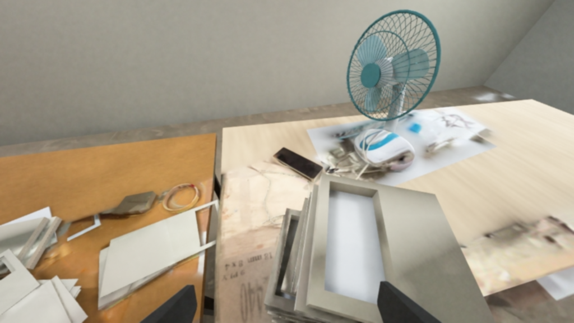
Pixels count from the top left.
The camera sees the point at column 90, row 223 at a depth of 42.5 cm.
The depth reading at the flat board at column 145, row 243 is 38.4 cm.
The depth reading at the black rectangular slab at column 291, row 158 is 55.2 cm.
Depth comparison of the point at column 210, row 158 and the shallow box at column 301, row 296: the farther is the point at column 210, row 158.
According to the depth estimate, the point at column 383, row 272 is 14.0 cm from the camera.
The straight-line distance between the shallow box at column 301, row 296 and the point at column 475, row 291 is 12.5 cm.
